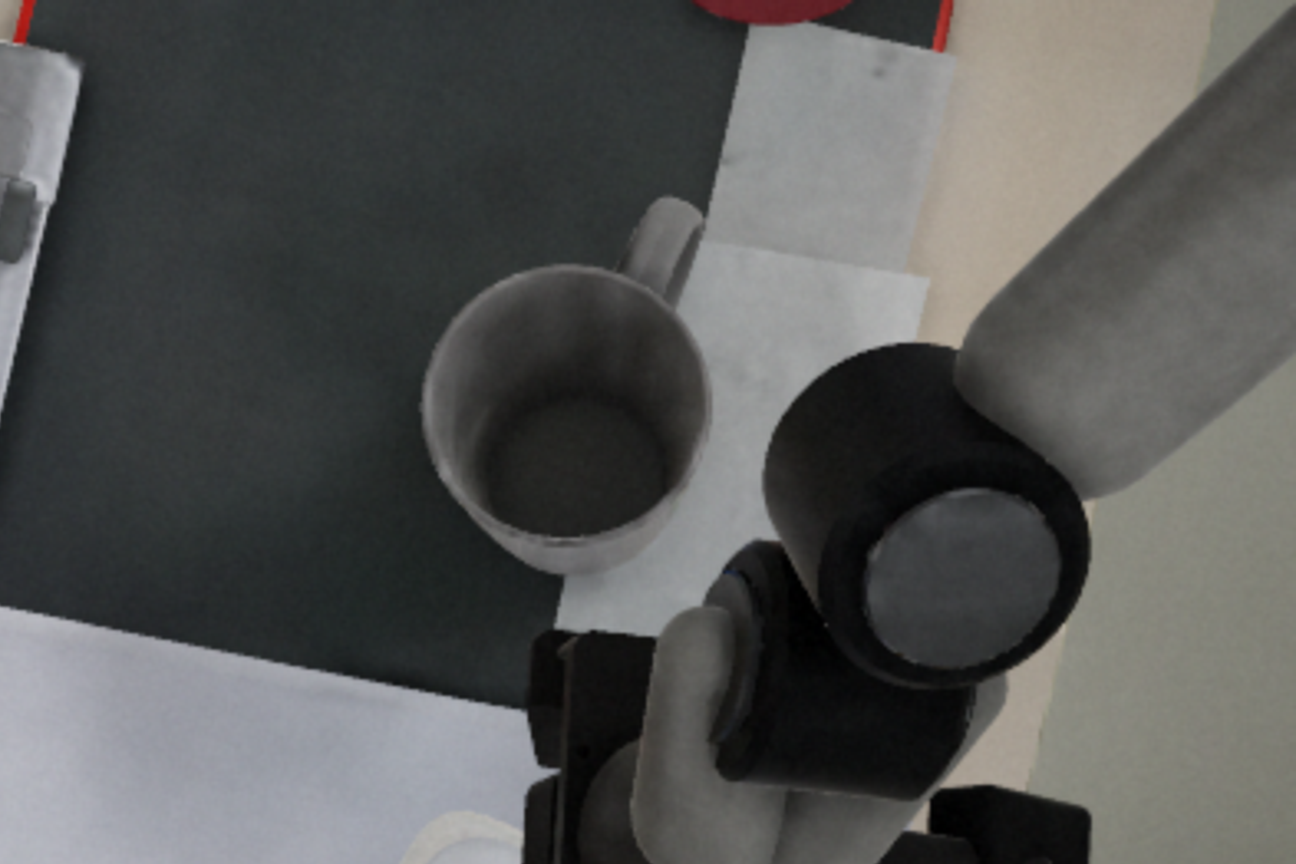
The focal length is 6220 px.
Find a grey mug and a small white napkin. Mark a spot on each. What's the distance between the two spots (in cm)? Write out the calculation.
Grey mug: at (595, 433), depth ≈ 190.9 cm
Small white napkin: at (845, 192), depth ≈ 192.4 cm
Offset across the image ≈ 10.8 cm
Depth offset = 192.4 − 190.9 = 1.5 cm
Total distance = √(offset across the image² + depth offset²) = √(10.8² + 1.5²) = 10.9 cm
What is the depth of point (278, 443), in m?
1.918
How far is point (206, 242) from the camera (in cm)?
193.2
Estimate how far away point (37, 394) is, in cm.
192.5
